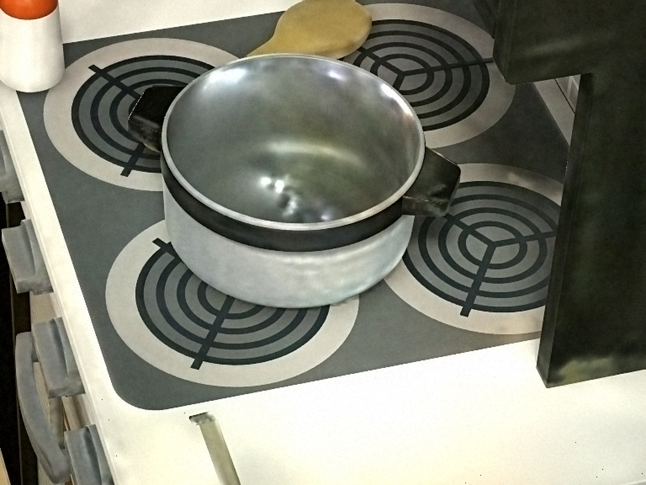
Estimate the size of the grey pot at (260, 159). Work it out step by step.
Real size ≈ 12.8 cm
Edges: (165, 225), (421, 124)
Size in pixels = √((421 − 165)² + (225 − 124)²) = 275 px
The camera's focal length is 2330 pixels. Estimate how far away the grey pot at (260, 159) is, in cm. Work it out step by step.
Depth = focal length × real size / size in pixels = 2330 × 12.8 / 275 = 108.5 cm
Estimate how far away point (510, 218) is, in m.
1.131
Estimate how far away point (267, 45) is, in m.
1.200
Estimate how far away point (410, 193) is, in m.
1.055
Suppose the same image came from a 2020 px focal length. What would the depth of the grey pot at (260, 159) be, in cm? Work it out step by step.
Depth = focal length × real size / size in pixels = 2020 × 12.8 / 275 = 94.0 cm
